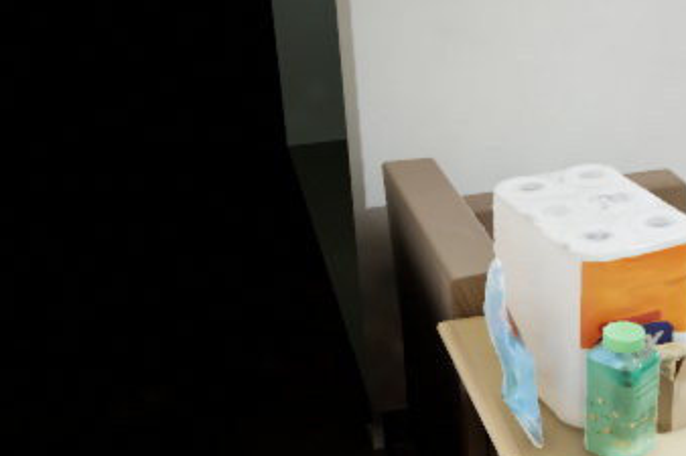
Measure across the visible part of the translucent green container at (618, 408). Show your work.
True span: about 10.2 cm
Opposite edges: (584, 400), (657, 404)
Span in the image = sqrt((657 - 584)^2 + (404 - 400)^2) = 73 px
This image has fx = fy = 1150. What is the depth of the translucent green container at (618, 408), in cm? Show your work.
Depth = focal length * true span / span in the image = 1150 * 10.2 / 73 = 160.7 cm
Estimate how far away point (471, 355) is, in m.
1.944
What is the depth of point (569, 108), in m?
2.759
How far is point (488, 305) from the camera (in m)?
1.663
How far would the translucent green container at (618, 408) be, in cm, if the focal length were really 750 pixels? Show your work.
Depth = focal length * true span / span in the image = 750 * 10.2 / 73 = 104.8 cm
